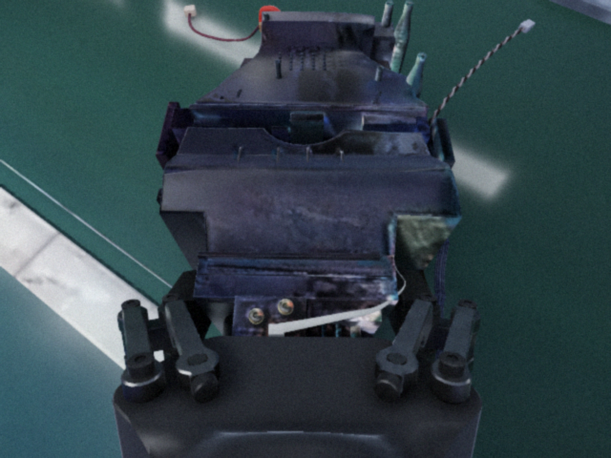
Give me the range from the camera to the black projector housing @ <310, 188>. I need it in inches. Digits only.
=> 6.6
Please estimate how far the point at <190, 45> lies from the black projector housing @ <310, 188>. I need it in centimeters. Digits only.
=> 30.4
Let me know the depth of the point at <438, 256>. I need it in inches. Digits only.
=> 8.3
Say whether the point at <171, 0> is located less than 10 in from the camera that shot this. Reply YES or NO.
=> NO
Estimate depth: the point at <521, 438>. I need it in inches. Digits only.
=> 9.9
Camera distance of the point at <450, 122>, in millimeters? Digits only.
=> 352
